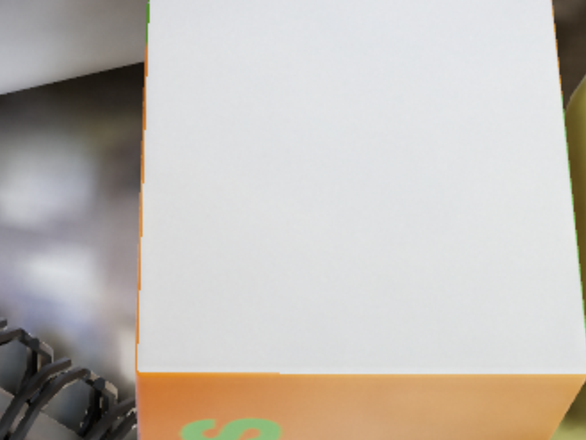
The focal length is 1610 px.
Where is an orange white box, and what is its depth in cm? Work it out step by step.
Position in the image: (385, 193)
Endpoints: (137, 285), (580, 285)
Size in the image = 580 − 137 = 443 px
Physical size ≈ 4.2 cm
Distance from the camera = focal length × physical size ÷ size in the image = 1610 × 4.2 ÷ 443 = 15.3 cm
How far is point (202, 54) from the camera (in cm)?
16.2
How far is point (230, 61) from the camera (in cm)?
16.2
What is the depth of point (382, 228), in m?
0.16
